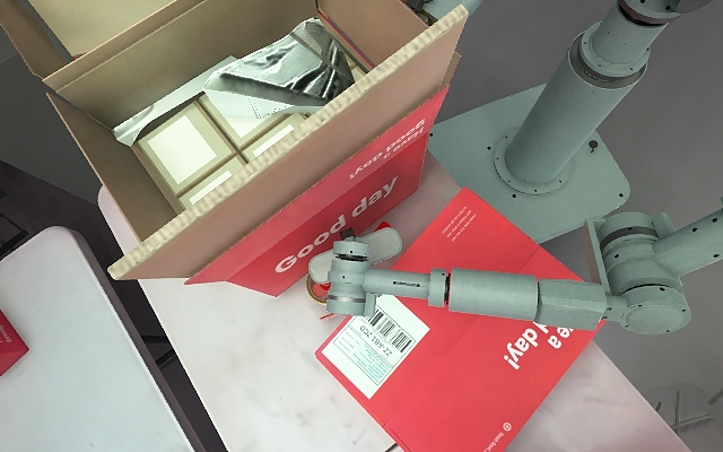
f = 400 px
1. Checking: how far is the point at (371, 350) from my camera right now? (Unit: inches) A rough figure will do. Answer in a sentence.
I'd estimate 27 in.
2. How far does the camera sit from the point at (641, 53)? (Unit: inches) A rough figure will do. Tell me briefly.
Depth: 31 in.
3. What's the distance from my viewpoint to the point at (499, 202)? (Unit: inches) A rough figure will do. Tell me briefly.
Maybe 52 in.
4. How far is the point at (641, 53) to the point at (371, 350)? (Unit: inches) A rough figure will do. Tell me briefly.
Around 31 in.
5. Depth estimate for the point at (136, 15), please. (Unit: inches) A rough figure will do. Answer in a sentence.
It's roughly 28 in from the lens.
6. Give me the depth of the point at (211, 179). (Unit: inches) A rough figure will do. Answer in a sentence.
It's about 26 in away.
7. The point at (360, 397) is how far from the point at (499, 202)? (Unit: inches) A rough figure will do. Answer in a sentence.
It's about 34 in.
